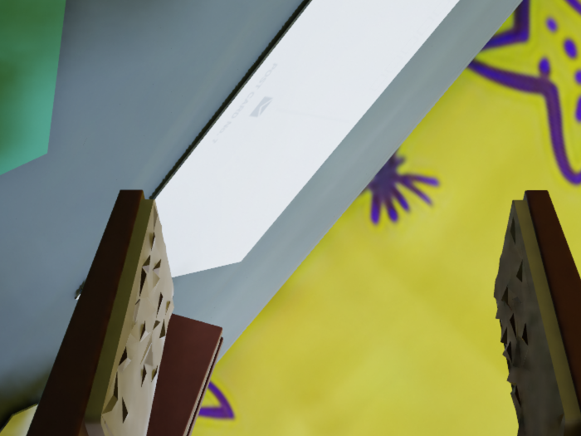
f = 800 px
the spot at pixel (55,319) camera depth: 23.0 cm.
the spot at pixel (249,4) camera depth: 17.6 cm.
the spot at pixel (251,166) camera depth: 24.7 cm.
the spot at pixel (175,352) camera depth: 26.3 cm.
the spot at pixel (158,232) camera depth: 12.6 cm.
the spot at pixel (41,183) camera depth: 17.0 cm.
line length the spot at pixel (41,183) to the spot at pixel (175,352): 10.7 cm.
